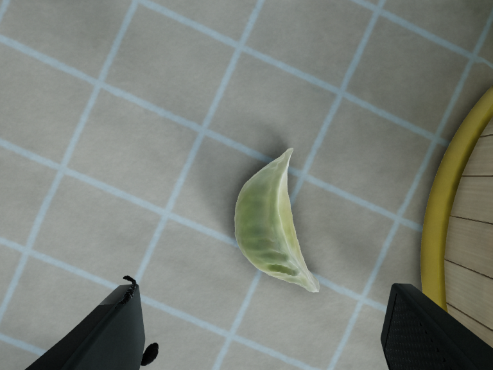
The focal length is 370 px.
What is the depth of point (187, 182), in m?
0.160
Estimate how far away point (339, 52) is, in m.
0.161
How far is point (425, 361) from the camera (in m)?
0.080
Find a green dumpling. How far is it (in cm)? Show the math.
Position in the image: (265, 214)
Edge pixels: (235, 233), (293, 222)
Apparent span = sqrt((293 - 235)^2 + (233 - 222)^2) = 59 px
Actual span: about 2.4 cm
Depth = focal length * actual span / apparent span = 370 * 2.4 / 59 = 15.1 cm
